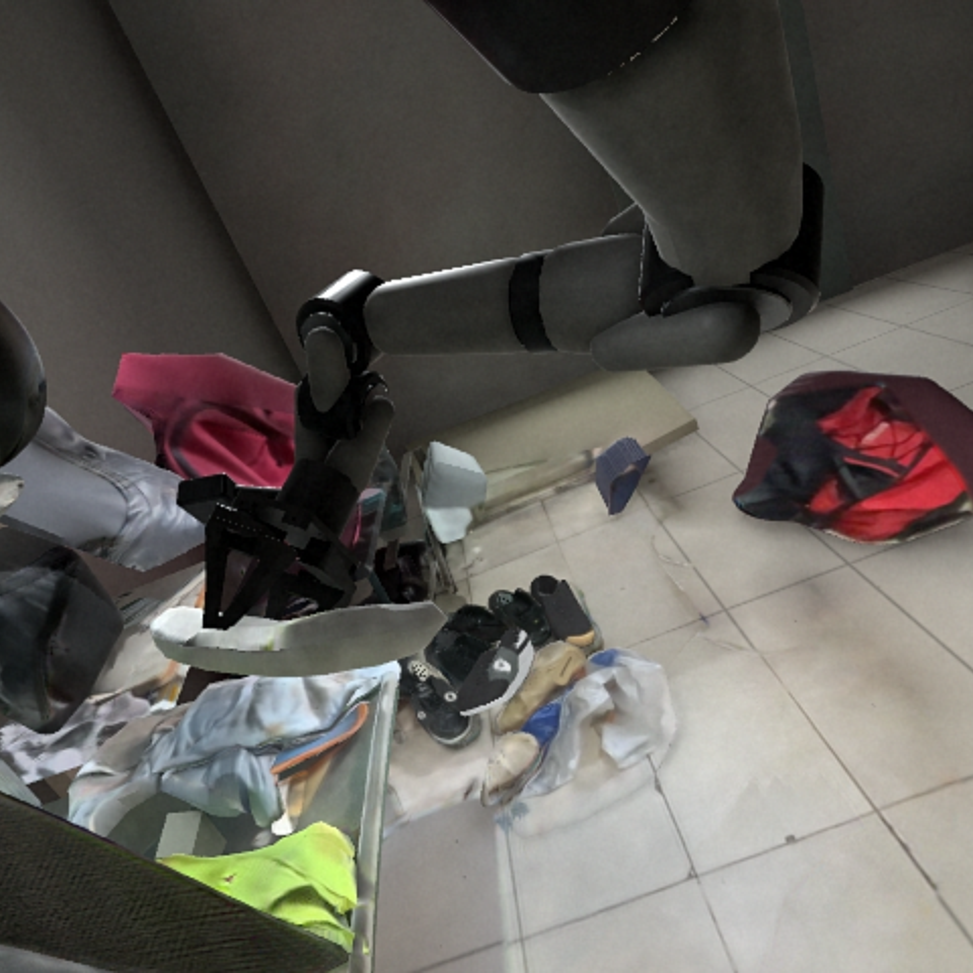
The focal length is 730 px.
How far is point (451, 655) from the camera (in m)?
1.85
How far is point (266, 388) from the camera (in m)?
1.44
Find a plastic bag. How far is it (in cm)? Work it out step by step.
Position in the image: (592, 722)
Edge pixels: (509, 818), (666, 675)
Span in the image = √((666 − 509)² + (818 − 675)²) = 212 px
Actual span ≈ 42.1 cm
Depth = focal length × actual span / span in the image = 730 × 42.1 / 212 = 145.0 cm
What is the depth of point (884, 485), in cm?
167.7
